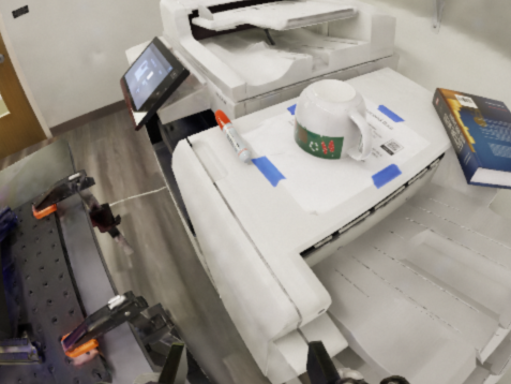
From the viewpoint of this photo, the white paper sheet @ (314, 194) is 379 millimeters away.
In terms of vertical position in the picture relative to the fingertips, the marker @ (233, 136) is further up.
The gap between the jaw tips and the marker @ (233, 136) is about 350 millimeters.
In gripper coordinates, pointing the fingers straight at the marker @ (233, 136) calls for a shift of 13 millimeters to the left and 151 millimeters up.
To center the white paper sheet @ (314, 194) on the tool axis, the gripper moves 100 millimeters to the right and 65 millimeters up.
